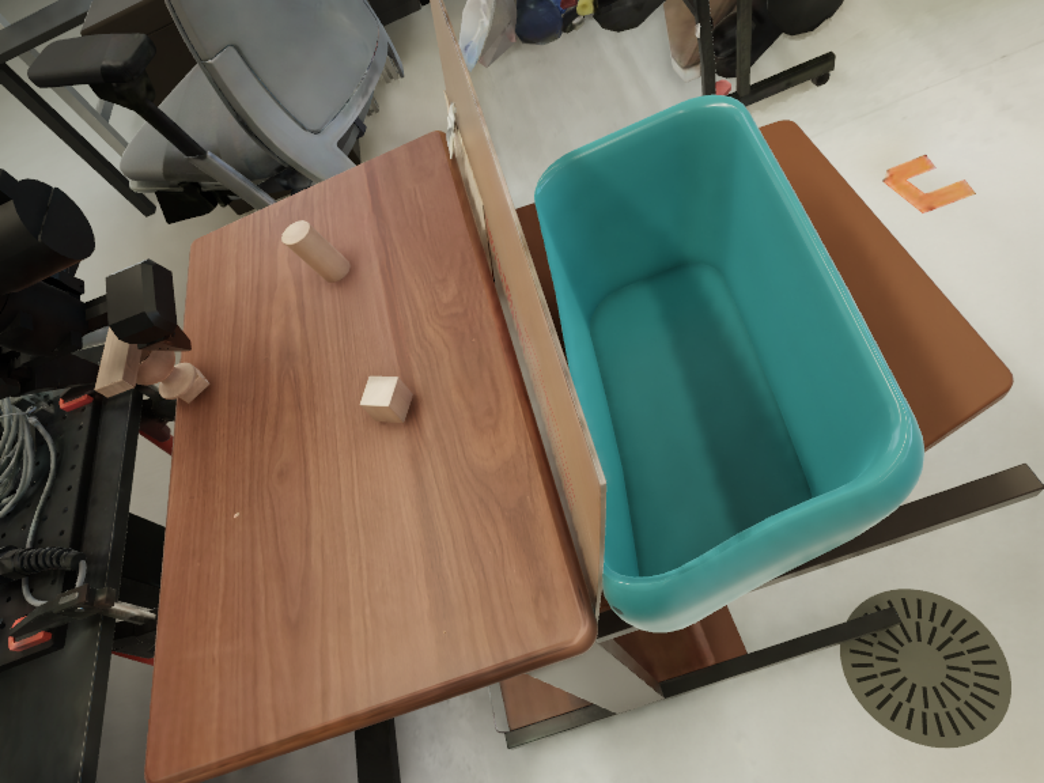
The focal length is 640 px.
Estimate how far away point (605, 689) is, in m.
0.800
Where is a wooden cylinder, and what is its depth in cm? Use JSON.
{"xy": [333, 263], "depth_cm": 65.3}
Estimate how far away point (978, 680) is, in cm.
93.8
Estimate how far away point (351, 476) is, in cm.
53.7
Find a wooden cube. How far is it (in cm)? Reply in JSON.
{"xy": [385, 403], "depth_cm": 52.6}
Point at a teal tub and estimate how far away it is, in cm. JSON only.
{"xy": [689, 295], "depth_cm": 68.7}
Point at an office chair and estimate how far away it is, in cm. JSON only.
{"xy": [257, 94], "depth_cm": 109.0}
